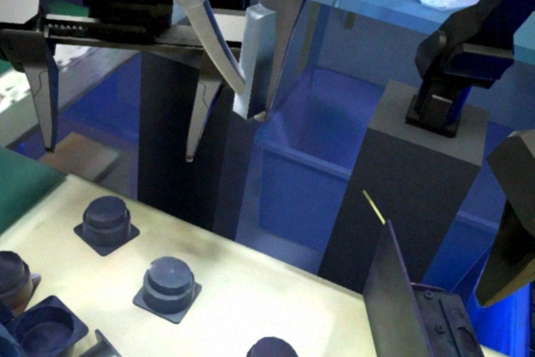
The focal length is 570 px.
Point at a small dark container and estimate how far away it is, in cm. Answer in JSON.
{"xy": [54, 325], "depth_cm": 41.3}
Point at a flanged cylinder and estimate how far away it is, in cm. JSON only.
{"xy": [160, 287], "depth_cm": 43.4}
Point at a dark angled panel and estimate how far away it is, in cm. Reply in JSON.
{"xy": [391, 312], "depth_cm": 41.6}
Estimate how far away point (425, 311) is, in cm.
44.7
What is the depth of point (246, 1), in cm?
75.2
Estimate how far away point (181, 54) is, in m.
0.778
